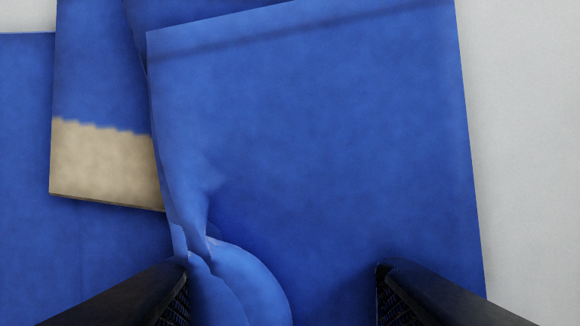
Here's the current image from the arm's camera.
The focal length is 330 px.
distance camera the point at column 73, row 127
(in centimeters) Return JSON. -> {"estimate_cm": 7.8}
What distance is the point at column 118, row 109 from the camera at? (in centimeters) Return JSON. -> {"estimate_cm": 7.7}
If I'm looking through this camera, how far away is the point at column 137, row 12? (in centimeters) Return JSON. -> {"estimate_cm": 6.7}
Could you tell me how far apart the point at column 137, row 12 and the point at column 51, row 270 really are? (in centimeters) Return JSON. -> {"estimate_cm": 6.8}
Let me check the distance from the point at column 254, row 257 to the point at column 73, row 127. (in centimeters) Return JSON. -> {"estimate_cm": 5.4}
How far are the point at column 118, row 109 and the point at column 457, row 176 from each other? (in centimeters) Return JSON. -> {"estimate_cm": 7.7}
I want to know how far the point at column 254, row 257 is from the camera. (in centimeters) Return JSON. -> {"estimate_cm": 6.9}
